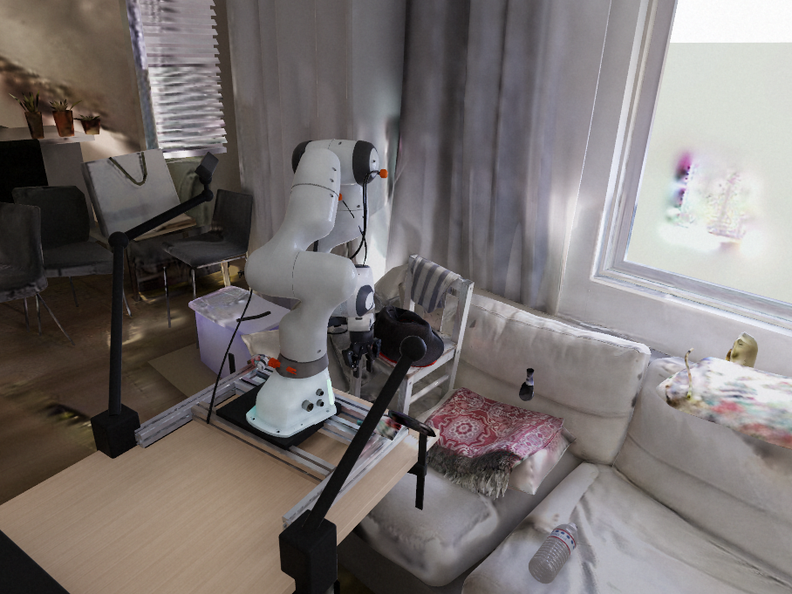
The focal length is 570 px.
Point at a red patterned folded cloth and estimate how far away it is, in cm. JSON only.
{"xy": [481, 438], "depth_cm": 175.6}
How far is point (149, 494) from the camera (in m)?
1.173
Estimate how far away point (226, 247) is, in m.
3.239
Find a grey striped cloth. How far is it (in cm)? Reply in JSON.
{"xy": [427, 281], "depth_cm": 194.2}
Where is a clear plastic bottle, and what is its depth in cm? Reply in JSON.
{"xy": [541, 560], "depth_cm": 137.5}
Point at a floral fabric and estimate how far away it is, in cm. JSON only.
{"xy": [778, 418], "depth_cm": 135.6}
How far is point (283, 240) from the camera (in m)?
1.234
